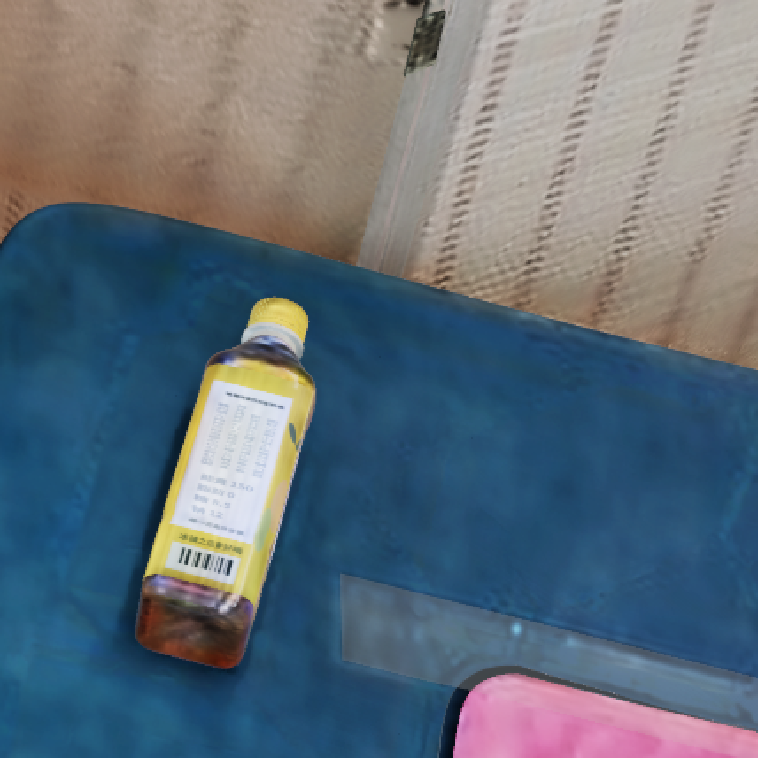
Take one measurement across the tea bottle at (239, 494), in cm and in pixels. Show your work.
True span ≈ 5.9 cm
Edges: (173, 475), (284, 507)
Apparent span = √((284 − 173)² + (507 − 475)²) = 116 px
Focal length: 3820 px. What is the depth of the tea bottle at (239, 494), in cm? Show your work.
Depth = focal length × true span ÷ apparent span = 3820 × 5.9 ÷ 116 = 194.3 cm
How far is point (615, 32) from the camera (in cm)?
212.6
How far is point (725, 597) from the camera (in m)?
1.994
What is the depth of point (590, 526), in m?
2.014
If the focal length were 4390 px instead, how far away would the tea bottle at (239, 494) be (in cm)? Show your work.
Depth = focal length × true span ÷ apparent span = 4390 × 5.9 ÷ 116 = 223.3 cm
